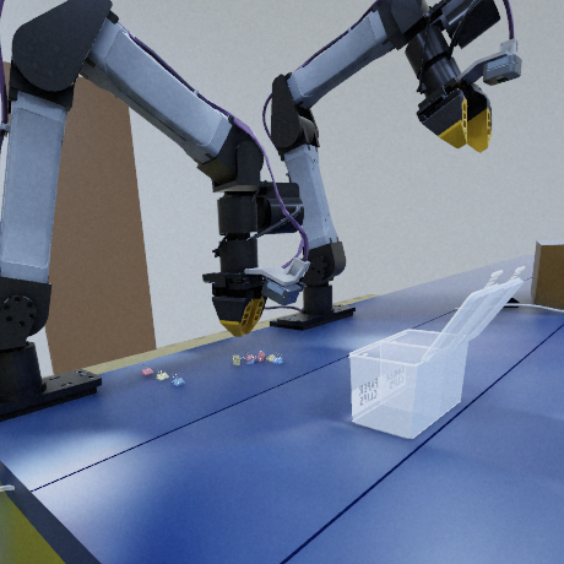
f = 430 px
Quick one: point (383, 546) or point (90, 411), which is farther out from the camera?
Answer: point (90, 411)
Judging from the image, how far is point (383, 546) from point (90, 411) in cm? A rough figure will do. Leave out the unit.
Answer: 36
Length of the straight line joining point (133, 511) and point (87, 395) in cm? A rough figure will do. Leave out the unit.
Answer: 28
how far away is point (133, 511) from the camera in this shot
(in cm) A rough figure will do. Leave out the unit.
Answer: 28
